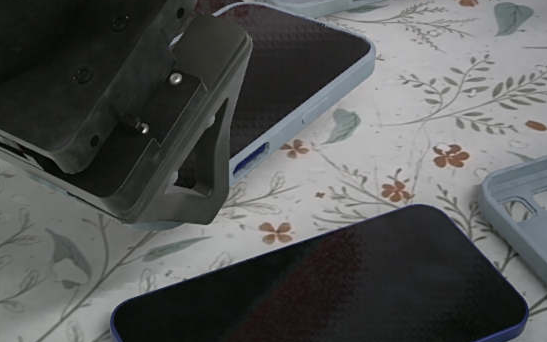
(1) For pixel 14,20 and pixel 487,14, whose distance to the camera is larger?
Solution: pixel 487,14
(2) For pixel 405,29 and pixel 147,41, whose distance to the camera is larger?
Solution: pixel 405,29
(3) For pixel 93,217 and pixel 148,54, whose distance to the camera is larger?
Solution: pixel 93,217
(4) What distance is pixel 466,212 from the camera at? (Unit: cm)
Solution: about 48.5 cm
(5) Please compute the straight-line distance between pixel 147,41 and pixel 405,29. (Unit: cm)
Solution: about 29.5 cm
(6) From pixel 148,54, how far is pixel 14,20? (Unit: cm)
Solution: about 3.8 cm
